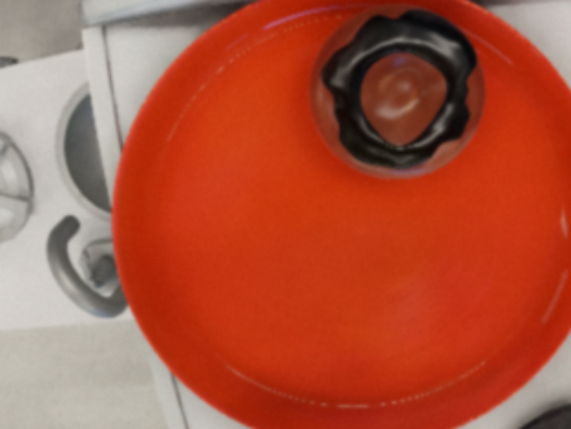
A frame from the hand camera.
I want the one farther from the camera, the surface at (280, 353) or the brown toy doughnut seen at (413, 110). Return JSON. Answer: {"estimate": "surface at (280, 353)"}
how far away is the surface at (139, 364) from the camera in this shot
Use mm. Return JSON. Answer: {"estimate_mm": 1195}
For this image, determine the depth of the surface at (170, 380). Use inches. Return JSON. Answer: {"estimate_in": 10.0}
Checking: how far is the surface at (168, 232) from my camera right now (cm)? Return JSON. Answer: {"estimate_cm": 23.4}
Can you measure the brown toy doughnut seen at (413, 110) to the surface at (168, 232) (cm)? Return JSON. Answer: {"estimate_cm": 10.5}
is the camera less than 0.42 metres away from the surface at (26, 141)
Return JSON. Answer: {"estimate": false}
